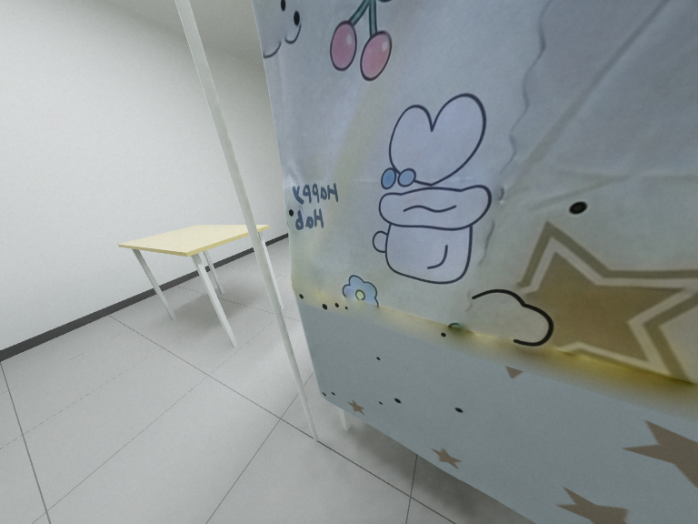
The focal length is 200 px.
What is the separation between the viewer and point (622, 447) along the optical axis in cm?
30.9

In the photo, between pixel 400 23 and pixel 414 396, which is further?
pixel 414 396

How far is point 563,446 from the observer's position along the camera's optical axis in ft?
1.17

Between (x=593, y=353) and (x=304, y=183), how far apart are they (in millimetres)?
568

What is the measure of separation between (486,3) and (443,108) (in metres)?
0.09

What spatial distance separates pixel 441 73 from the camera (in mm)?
242

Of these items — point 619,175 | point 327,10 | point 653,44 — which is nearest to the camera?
point 653,44

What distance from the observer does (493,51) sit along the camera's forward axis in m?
0.21

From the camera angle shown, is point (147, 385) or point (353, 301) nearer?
point (353, 301)

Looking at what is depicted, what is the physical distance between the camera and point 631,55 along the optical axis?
0.18 metres

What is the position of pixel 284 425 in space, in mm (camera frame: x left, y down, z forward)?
(295, 750, 931)

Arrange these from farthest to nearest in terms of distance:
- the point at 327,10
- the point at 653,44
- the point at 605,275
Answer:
1. the point at 327,10
2. the point at 605,275
3. the point at 653,44

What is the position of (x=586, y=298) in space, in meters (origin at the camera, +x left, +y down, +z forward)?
(-0.312, 0.048, 0.266)

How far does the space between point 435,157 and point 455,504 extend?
1030mm

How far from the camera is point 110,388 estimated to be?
122.5 centimetres

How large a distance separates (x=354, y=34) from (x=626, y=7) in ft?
0.93

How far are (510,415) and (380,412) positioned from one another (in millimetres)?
355

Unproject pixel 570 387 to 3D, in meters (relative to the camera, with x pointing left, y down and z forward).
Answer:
(-0.343, 0.194, 0.314)

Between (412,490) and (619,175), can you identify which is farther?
(412,490)

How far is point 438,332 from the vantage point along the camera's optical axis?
1.297 ft

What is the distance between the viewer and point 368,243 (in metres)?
0.40

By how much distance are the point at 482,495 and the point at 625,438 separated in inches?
24.66

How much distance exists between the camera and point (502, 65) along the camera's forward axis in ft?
0.70
